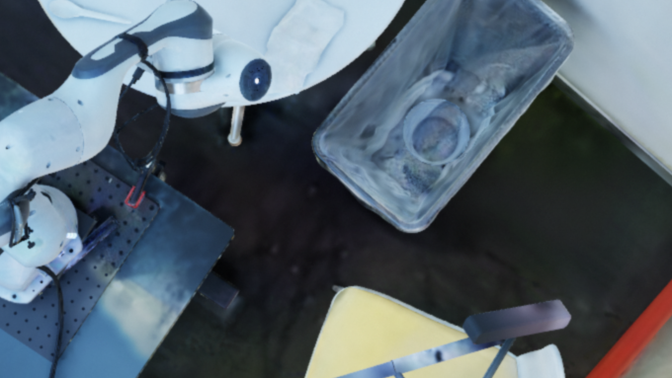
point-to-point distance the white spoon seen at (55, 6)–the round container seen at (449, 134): 3.7 ft.
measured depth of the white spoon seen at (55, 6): 10.3 ft.
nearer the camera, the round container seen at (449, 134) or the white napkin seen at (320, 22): The white napkin.
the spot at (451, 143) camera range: 12.9 ft.
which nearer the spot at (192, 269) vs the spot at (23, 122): The spot at (23, 122).
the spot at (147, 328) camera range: 10.6 ft.
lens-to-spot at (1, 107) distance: 10.8 ft.
